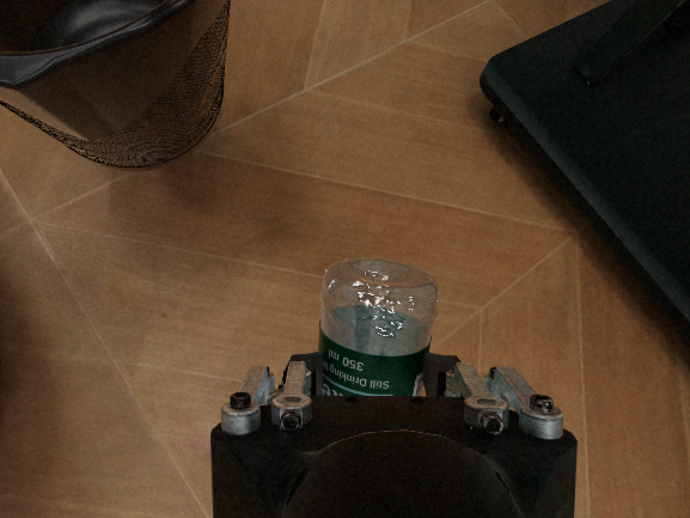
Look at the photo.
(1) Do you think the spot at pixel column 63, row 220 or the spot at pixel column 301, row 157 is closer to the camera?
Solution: The spot at pixel column 63, row 220.
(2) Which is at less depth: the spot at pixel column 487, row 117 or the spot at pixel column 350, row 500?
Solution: The spot at pixel column 350, row 500.
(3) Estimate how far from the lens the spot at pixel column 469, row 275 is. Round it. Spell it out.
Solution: Sixty centimetres.
